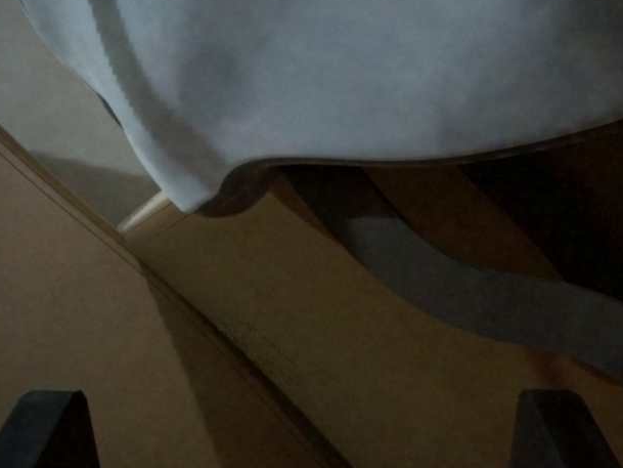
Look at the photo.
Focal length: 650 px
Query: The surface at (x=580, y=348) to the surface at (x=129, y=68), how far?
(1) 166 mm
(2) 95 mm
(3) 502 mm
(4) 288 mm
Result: (2) 95 mm
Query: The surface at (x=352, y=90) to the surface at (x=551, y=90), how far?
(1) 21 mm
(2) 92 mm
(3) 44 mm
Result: (1) 21 mm
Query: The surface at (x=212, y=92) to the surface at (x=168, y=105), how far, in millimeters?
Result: 9 mm
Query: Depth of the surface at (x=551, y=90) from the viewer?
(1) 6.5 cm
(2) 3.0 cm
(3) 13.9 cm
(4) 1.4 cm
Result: (1) 6.5 cm
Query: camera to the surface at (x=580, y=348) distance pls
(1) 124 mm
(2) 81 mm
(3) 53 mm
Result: (1) 124 mm
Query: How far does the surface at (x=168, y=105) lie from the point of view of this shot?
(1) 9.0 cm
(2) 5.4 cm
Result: (1) 9.0 cm
